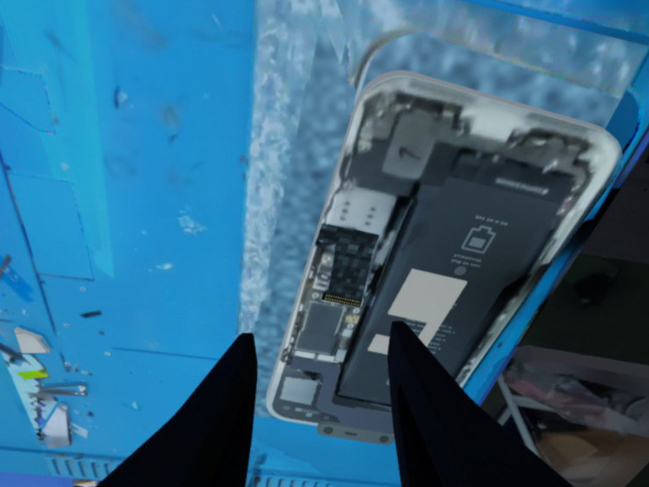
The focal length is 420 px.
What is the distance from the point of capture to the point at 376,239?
12.3 centimetres

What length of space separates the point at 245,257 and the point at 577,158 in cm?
9.9

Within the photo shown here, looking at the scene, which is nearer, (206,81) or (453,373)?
(206,81)

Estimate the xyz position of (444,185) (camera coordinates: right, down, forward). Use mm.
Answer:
(32, -16, 112)

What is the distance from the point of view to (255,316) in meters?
0.153

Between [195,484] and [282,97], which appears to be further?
[282,97]

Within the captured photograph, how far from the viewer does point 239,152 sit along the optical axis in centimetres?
11.9

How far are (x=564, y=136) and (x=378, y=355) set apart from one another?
0.301ft

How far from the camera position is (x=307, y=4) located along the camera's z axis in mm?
95

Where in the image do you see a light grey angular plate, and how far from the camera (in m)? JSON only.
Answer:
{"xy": [437, 296], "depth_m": 0.132}

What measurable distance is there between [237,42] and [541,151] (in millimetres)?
81

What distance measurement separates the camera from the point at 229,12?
3.89 inches

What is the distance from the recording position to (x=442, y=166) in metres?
0.109

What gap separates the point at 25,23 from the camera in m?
0.101

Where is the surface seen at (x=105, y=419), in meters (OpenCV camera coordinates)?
(-0.103, 0.083, 0.197)

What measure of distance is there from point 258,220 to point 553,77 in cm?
8.8

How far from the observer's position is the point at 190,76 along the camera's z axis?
0.107 metres

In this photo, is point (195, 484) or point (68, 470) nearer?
point (195, 484)
